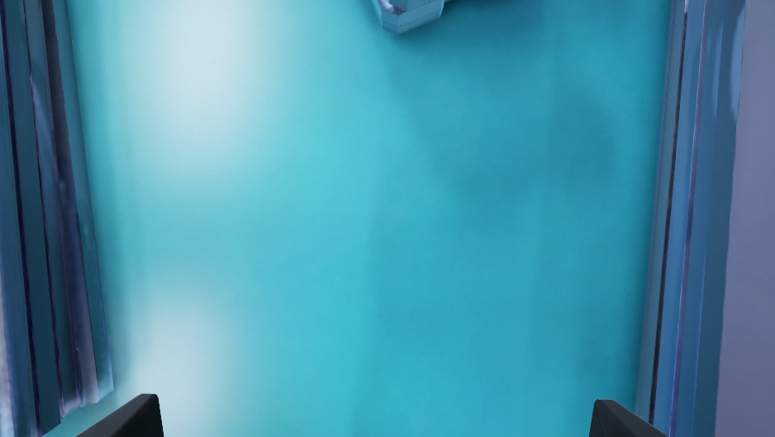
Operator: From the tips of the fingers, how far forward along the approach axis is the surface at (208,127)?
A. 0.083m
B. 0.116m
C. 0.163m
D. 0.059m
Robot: B
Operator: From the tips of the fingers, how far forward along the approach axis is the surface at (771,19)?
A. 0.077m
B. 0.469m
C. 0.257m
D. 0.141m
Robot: A
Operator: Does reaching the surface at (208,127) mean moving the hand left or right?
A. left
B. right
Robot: A
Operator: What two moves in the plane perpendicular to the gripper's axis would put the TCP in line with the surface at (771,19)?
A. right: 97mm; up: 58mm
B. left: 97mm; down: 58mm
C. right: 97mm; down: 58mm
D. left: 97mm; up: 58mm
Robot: A
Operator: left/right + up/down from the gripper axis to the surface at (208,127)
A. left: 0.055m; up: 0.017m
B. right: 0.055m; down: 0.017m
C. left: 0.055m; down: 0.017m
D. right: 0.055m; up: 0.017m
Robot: A
